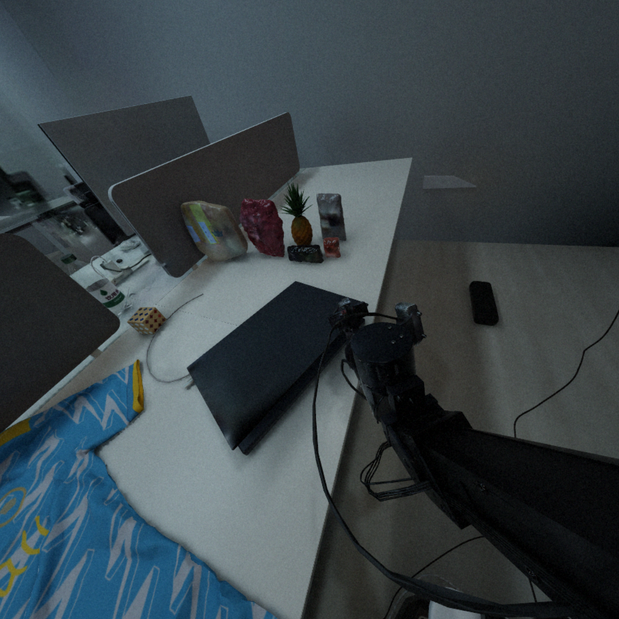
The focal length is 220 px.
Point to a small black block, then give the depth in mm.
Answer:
(485,299), 1359 mm

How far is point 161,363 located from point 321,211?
65.2 centimetres

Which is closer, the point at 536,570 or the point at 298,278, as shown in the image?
the point at 536,570

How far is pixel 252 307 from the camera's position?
0.641 m

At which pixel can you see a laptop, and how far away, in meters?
[282, 366], 0.424 meters

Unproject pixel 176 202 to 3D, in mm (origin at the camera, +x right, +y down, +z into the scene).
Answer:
(-463, -377, 712)

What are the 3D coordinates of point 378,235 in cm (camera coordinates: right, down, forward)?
(24.5, -27.5, 78.4)

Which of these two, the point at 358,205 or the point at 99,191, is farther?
the point at 358,205

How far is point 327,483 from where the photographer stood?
357 millimetres

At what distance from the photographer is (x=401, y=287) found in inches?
64.00

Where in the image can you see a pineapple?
[301,221]

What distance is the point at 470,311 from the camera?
4.600 ft

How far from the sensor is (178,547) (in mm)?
327

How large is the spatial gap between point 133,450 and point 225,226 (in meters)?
0.620

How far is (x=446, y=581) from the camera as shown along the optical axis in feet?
2.521

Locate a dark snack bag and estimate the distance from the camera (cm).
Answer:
(314,256), 70.5 cm

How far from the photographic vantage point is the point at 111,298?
667 mm

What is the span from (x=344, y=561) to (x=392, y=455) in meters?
0.376

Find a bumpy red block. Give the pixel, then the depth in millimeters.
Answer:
(269,226), 687 millimeters

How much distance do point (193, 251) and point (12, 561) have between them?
30.36 inches

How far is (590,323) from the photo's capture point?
1242 millimetres

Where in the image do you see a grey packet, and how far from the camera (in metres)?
[333,220], 0.730 metres

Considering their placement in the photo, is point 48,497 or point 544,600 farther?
point 544,600
